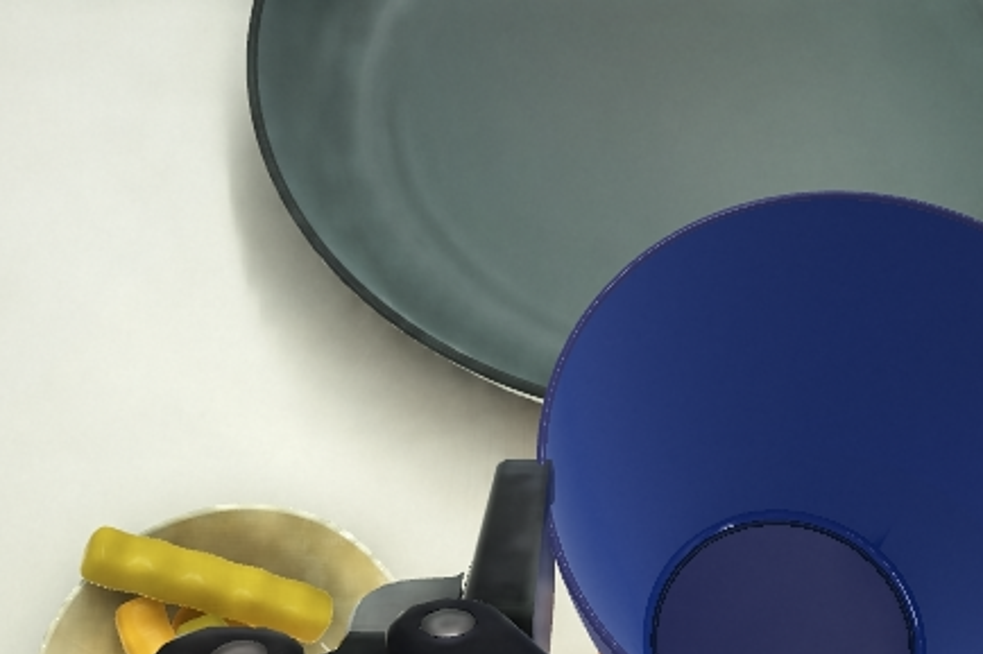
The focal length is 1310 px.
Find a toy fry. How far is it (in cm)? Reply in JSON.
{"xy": [288, 609], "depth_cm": 29.0}
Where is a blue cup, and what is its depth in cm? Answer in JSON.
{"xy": [807, 537], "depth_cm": 23.7}
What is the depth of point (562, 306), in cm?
34.9
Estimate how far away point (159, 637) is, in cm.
28.4
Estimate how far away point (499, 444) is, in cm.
33.8
